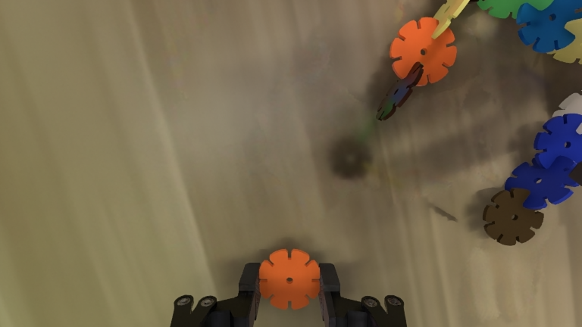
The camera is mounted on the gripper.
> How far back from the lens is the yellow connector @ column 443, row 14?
11.8 centimetres
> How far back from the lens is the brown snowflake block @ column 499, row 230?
13.1 centimetres
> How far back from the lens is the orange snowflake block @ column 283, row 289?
12.1 centimetres
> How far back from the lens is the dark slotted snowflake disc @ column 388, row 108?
11.9 centimetres
